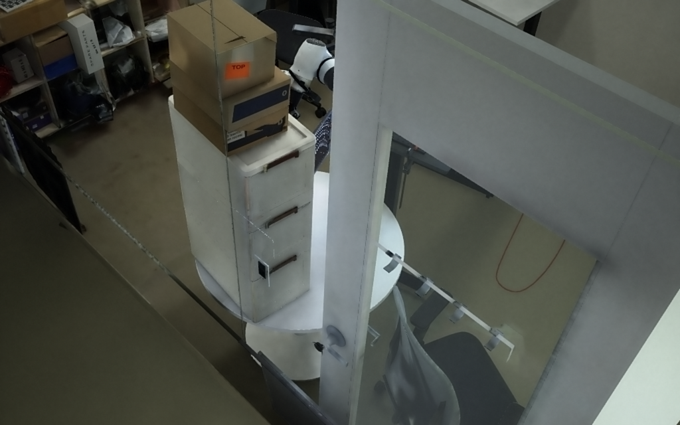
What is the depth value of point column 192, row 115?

It's about 2.34 metres away.

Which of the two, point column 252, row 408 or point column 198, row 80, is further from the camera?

Looks like point column 252, row 408.

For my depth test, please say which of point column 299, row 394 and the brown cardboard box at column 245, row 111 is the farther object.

I'd go with point column 299, row 394.

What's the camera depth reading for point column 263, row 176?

2.30 metres.

